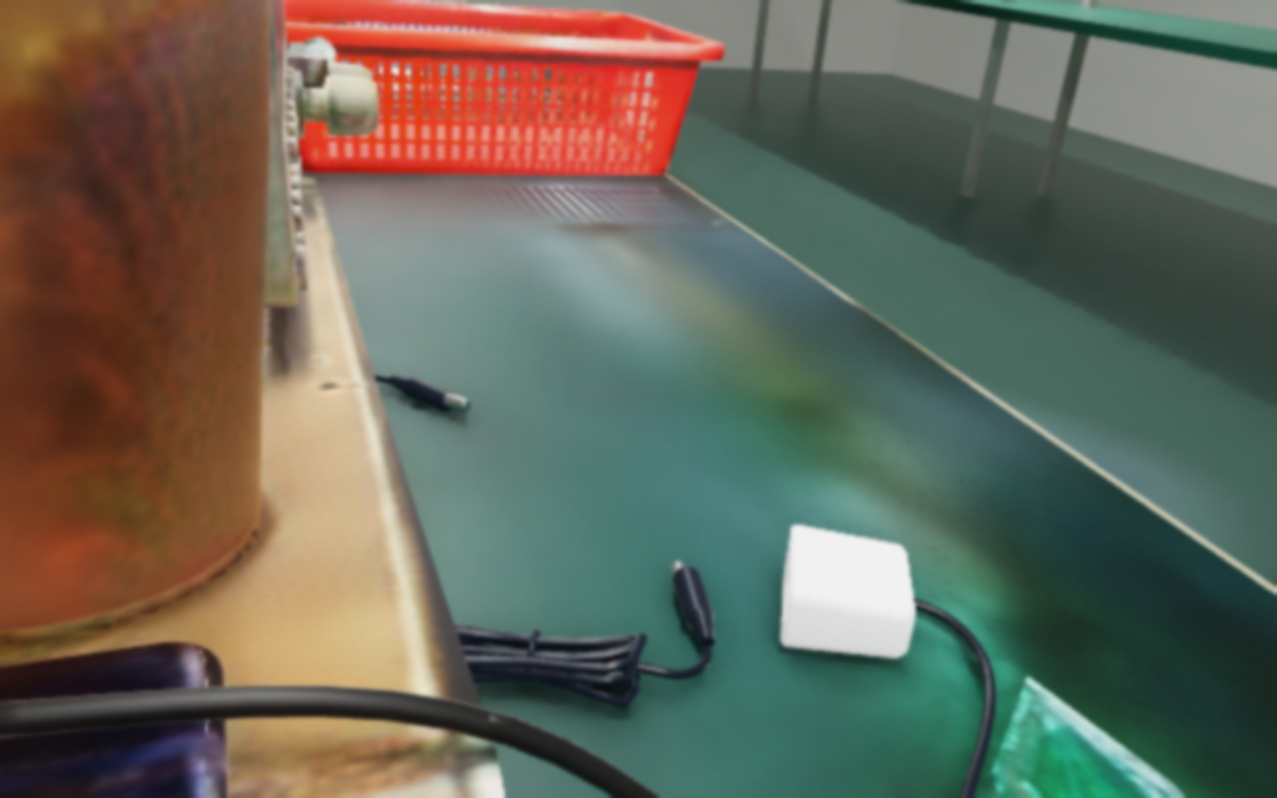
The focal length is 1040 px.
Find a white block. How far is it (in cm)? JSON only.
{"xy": [835, 569], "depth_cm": 30.8}
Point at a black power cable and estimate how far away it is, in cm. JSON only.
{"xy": [585, 665], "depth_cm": 27.3}
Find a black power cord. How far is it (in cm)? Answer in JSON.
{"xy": [950, 621], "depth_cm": 31.0}
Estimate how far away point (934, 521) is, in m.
0.380
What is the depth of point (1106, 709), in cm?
29.3
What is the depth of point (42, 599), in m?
0.169
